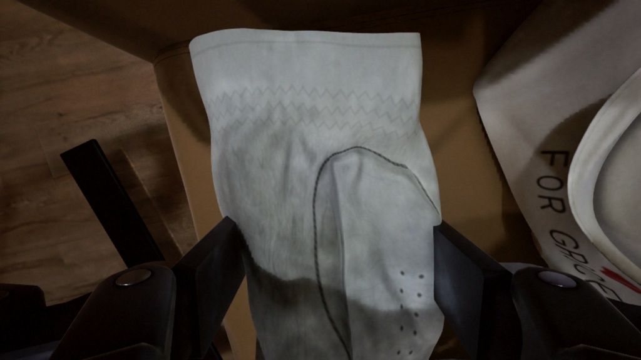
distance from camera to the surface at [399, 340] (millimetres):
76
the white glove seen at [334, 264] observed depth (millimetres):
74
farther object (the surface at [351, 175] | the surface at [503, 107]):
surface at [503, 107]
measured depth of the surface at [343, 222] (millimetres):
76
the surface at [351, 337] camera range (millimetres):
70
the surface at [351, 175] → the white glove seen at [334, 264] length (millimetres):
26
